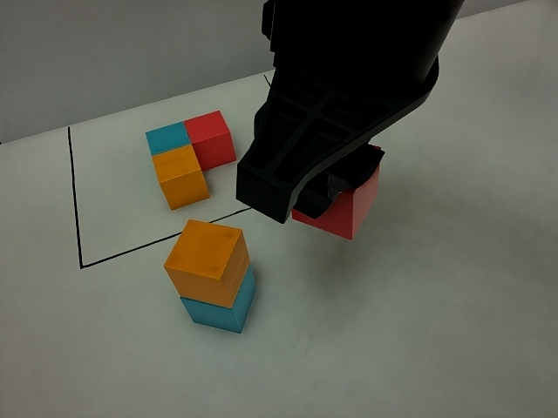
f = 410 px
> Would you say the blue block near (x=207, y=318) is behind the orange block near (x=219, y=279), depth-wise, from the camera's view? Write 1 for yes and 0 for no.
1
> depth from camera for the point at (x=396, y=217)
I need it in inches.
15 in
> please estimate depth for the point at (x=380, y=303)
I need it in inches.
12 in
